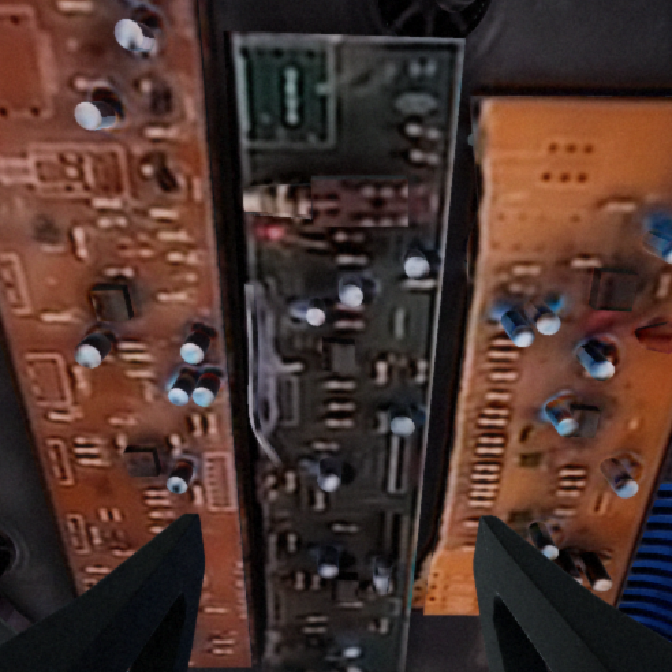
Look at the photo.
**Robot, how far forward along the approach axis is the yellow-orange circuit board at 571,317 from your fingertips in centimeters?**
4.4

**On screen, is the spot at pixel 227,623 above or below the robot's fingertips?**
below

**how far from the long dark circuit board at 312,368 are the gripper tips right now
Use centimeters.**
4.6

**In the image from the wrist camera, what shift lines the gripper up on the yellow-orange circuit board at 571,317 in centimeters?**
5.7 right, 3.0 up

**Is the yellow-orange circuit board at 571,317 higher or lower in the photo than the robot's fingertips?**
higher

